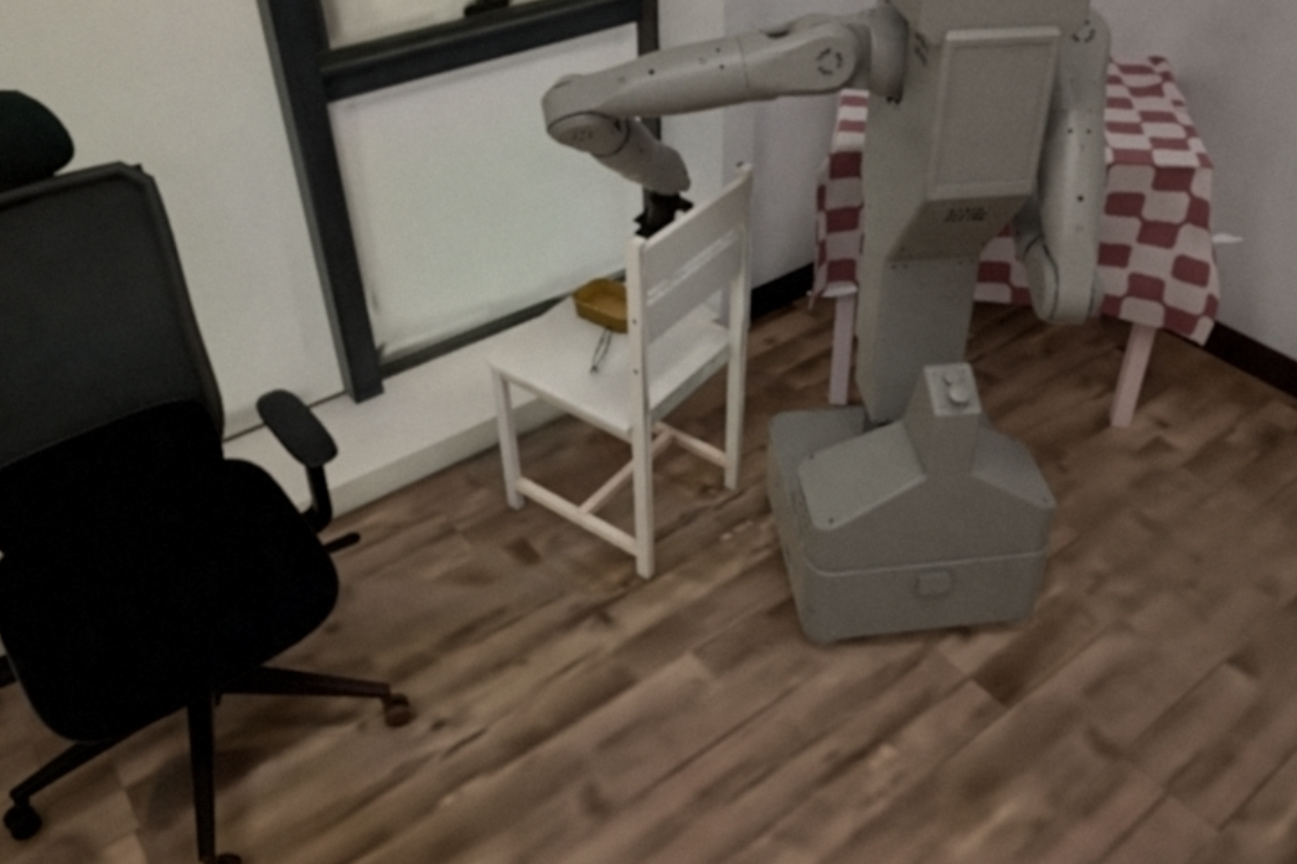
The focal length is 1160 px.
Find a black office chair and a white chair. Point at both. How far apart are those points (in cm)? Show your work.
Black office chair: pixel (81, 593), depth ≈ 190.1 cm
White chair: pixel (549, 367), depth ≈ 244.5 cm
Difference across the image ≈ 77.3 cm
Depth difference = 244.5 - 190.1 = 54.4 cm
Straight-line distance = √(difference across the image² + depth difference²) = √(77.3² + 54.4²) = 94.5 cm
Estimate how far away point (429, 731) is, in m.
2.21
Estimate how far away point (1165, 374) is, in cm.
316.9
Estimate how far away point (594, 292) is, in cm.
265.4
